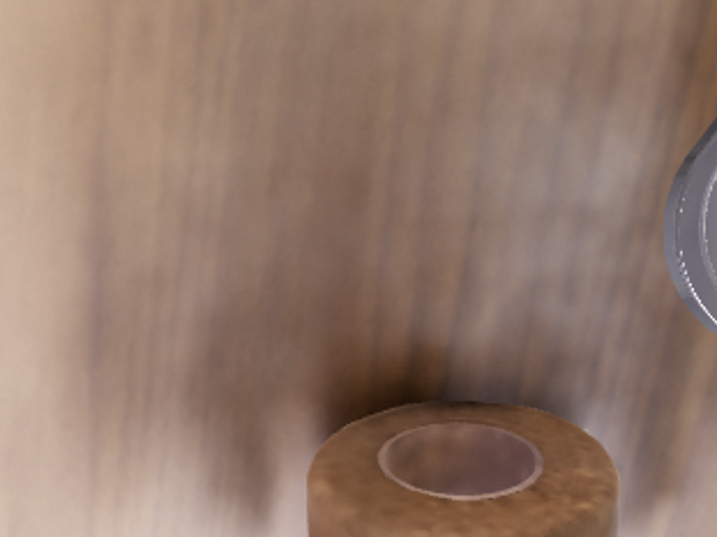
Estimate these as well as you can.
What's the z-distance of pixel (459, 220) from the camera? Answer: Close to 0.169 meters.
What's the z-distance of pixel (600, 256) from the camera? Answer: Close to 0.169 meters.
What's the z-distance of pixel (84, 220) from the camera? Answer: Close to 0.175 meters.
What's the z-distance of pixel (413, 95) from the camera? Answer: Close to 0.164 meters.
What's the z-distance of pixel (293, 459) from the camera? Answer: Close to 0.184 meters.
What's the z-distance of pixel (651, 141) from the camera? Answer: Close to 0.163 meters.
